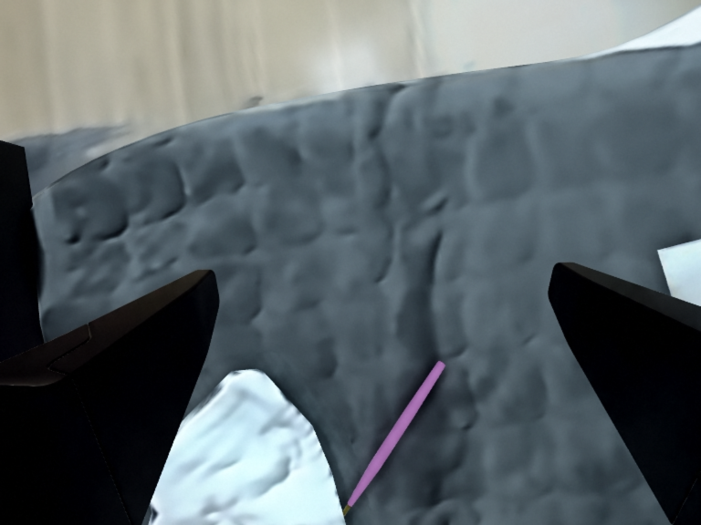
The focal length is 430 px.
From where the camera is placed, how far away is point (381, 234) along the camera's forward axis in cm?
28.5

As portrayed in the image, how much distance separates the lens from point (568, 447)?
0.872 feet

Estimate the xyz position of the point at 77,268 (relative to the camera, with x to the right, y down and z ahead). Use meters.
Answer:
(-0.199, 0.004, 0.313)

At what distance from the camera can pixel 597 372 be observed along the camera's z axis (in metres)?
0.09

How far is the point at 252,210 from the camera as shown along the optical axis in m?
0.30

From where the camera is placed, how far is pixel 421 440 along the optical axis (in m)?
0.28

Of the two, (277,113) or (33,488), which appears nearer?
(33,488)

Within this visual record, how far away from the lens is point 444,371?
0.28m

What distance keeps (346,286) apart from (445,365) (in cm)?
8.3

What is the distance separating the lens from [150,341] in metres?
0.08

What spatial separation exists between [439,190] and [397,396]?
0.14 metres

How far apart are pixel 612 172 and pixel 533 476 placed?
194mm

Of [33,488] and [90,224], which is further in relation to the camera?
[90,224]

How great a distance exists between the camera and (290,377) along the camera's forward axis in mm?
301

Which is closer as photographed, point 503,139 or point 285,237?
point 503,139

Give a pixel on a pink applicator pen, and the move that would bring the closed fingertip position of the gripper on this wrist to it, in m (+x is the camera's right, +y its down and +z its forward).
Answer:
(409, 412), offset (0.028, 0.089, 0.159)

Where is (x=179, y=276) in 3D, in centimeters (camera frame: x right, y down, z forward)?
(-12.2, 1.0, 30.6)

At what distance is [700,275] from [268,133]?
0.916 ft
